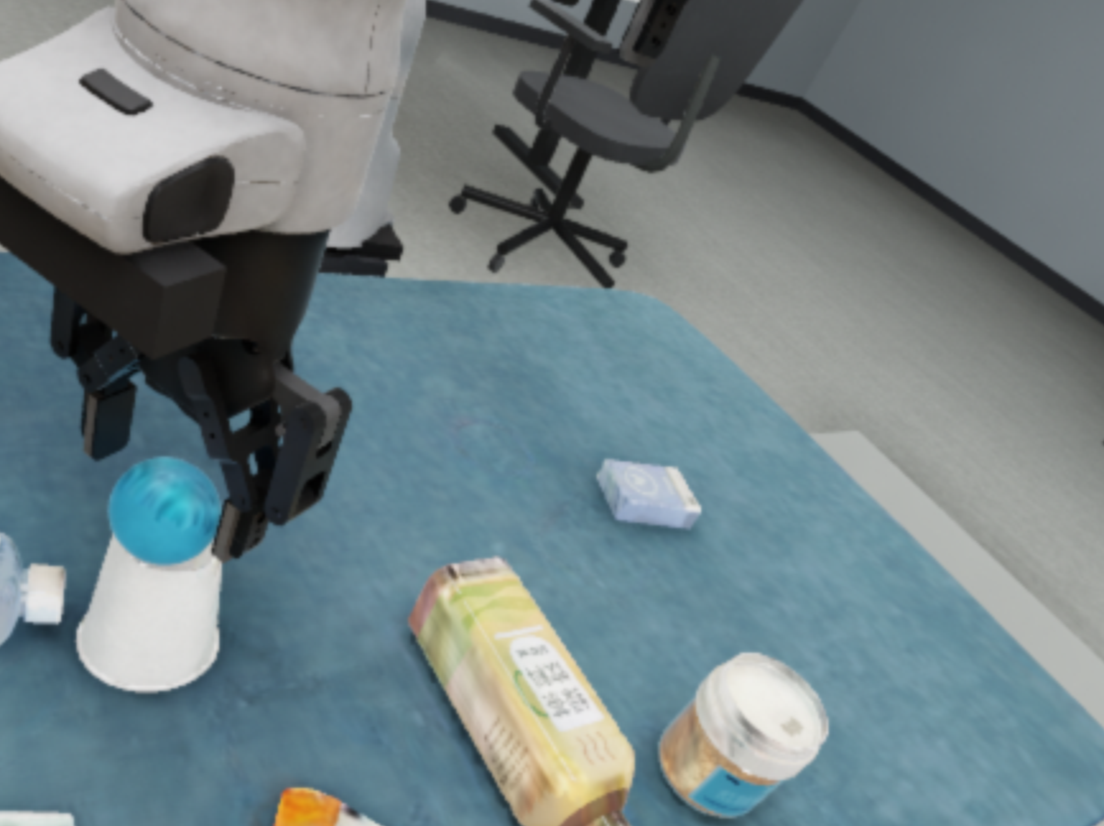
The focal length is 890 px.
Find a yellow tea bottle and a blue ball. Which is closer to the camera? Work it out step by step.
Yellow tea bottle: at (577, 773), depth ~ 45.4 cm
Blue ball: at (182, 503), depth ~ 40.5 cm
Comparison: 40.5 < 45.4
Closer: blue ball
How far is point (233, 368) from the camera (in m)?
0.343
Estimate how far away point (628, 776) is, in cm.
47.2
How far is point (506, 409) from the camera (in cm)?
79.0
